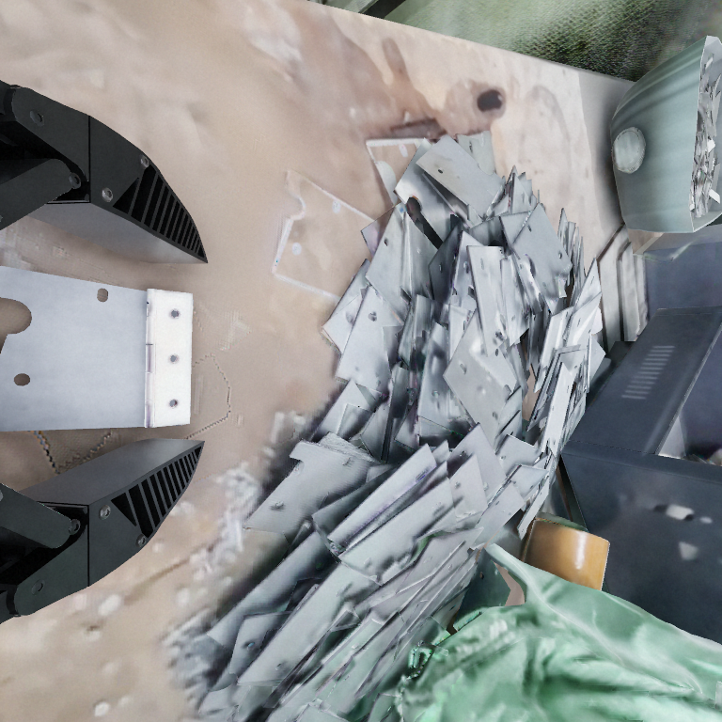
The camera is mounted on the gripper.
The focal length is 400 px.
What's the depth to the grey metal plate at (x=72, y=329)? around 15 cm
What depth does the camera see the spot at pixel (x=402, y=9) at? around 42 cm
So how far away from us is the white hinge at (x=159, y=367) in this picture? around 17 cm
Which has the lower depth value, the spot at pixel (x=164, y=260) or the spot at pixel (x=624, y=452)? the spot at pixel (x=164, y=260)
Give me the depth of the spot at pixel (x=635, y=105). around 49 cm
Is the spot at pixel (x=89, y=497) in excess of 15 cm from the lens? no
